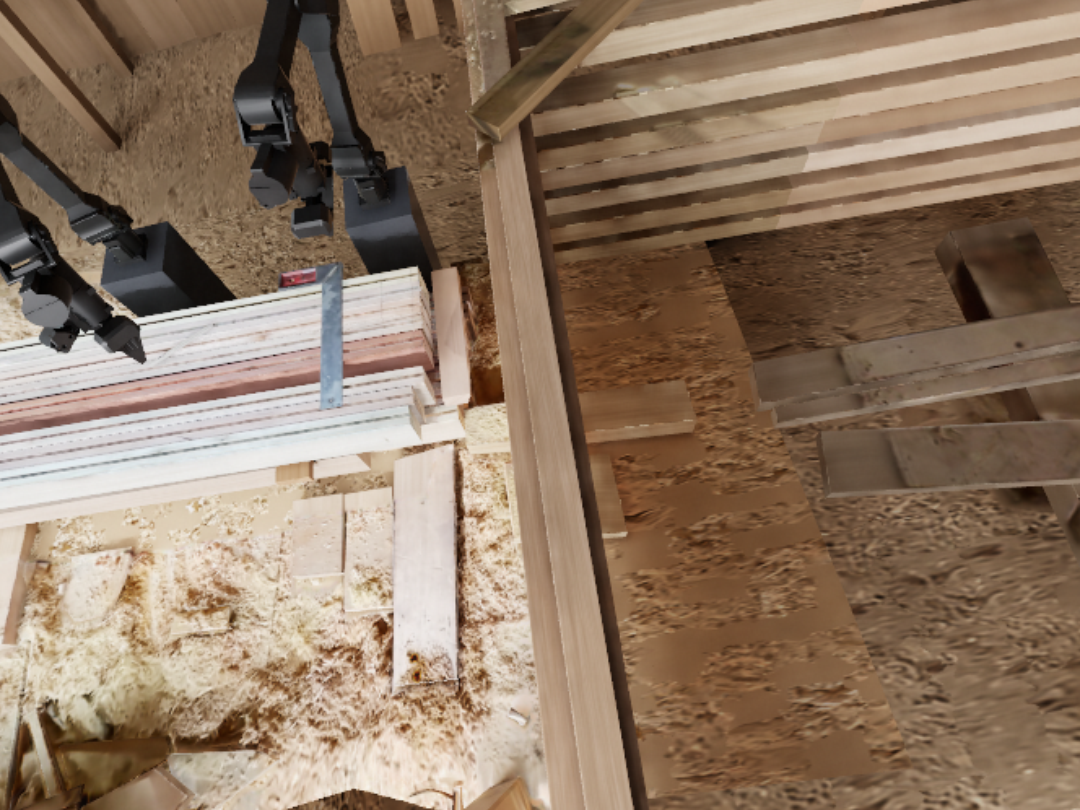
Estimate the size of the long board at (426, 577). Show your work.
Actual span ~ 41.7 cm
Opposite edges: (426, 450), (426, 682)
Span in the image = 682 - 450 = 232 px
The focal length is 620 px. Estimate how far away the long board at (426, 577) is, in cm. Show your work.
Distance = focal length * actual span / span in the image = 620 * 41.7 / 232 = 111.4 cm
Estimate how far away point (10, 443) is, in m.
1.176
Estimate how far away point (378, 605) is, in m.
1.124
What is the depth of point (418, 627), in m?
1.085
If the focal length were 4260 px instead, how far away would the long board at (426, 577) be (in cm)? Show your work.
Distance = focal length * actual span / span in the image = 4260 * 41.7 / 232 = 765.7 cm
